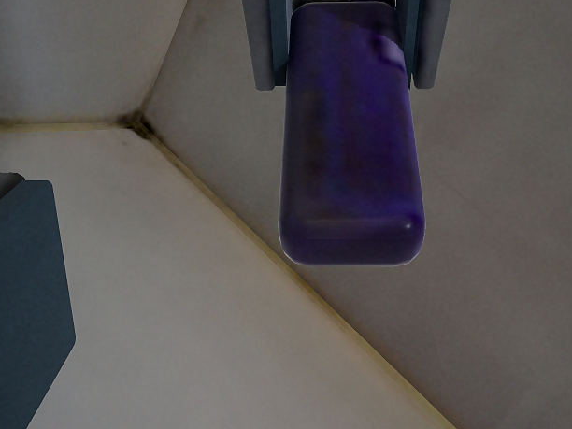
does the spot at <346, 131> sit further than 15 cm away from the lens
Nope.
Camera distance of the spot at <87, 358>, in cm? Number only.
34.2
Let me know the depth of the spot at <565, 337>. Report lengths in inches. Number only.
15.0
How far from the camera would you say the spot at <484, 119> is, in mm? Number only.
389
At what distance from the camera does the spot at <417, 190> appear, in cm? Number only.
11.0
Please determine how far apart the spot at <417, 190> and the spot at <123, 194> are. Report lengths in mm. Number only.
384
